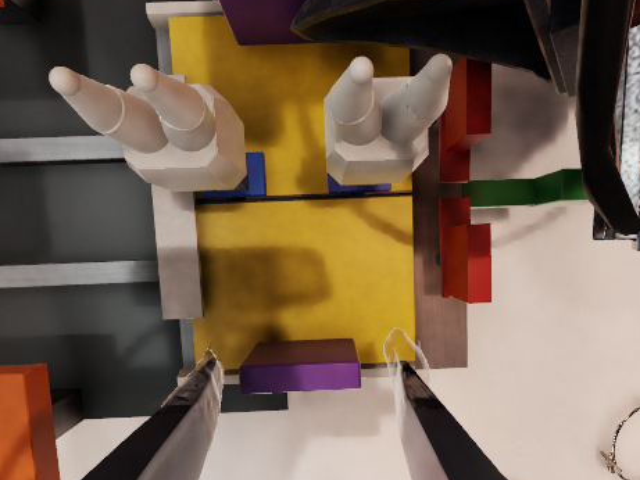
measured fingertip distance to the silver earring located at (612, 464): 206 mm
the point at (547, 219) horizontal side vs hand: right
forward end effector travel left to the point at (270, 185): 47 mm
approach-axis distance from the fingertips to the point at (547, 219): 94 mm
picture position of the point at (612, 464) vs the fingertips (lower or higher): lower
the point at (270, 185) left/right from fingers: left 15 mm
